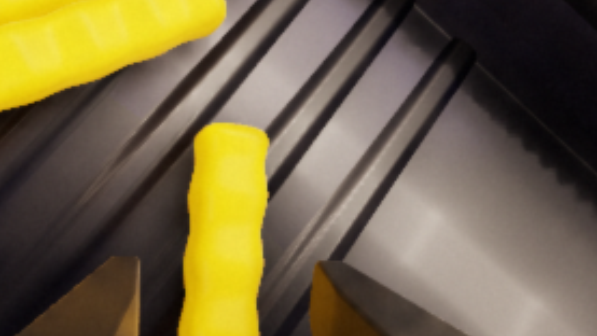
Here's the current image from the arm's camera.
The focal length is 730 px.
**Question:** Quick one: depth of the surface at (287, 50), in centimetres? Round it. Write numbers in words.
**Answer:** fourteen centimetres

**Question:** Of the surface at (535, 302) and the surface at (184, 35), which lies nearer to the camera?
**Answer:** the surface at (184, 35)

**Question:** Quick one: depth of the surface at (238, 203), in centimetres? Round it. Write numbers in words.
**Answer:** twelve centimetres

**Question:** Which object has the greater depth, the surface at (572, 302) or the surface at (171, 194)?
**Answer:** the surface at (572, 302)

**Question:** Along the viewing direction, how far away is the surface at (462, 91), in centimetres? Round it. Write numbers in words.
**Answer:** sixteen centimetres

